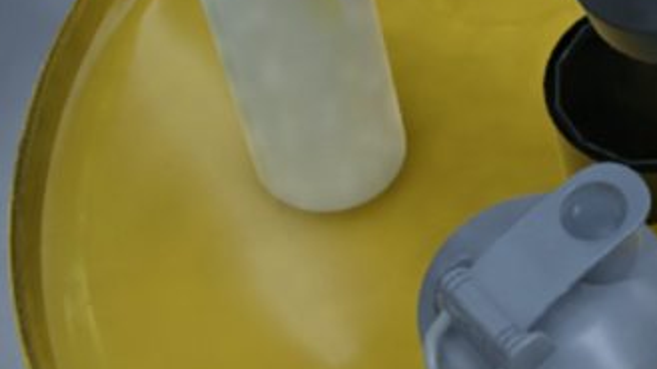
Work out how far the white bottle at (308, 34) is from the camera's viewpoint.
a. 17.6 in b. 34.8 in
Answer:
b
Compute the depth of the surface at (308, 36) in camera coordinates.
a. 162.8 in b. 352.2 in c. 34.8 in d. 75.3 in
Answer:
c
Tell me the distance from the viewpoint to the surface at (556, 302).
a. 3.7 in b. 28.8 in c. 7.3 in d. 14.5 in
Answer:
b
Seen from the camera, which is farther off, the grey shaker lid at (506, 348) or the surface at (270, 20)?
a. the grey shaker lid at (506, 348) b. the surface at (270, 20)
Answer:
b
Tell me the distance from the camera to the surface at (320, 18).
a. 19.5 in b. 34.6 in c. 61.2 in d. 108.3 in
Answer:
b
